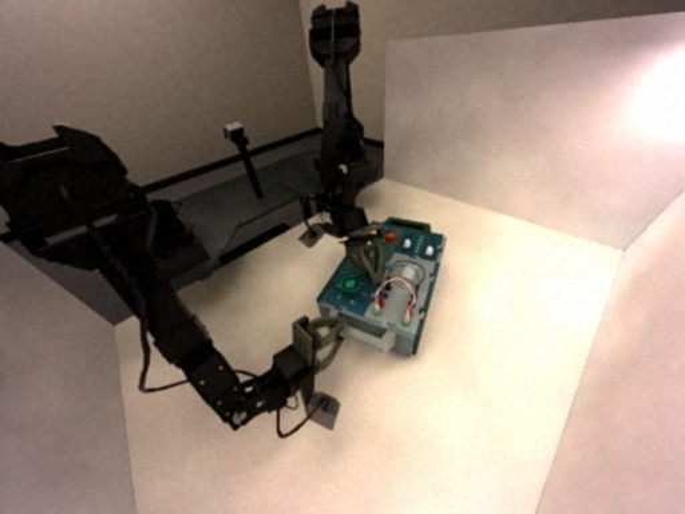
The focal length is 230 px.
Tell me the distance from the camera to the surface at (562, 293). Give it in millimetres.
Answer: 545 mm
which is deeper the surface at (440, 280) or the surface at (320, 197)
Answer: the surface at (320, 197)
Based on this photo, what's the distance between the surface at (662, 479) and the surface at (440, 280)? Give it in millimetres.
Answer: 435 mm
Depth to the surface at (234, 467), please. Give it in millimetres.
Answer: 371 mm
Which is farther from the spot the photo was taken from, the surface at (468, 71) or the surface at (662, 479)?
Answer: the surface at (468, 71)
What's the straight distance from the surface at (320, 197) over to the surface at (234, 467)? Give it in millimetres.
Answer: 951 mm
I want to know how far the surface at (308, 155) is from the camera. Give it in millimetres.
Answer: 1090 mm
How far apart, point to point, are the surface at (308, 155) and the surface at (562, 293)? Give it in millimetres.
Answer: 1029 mm
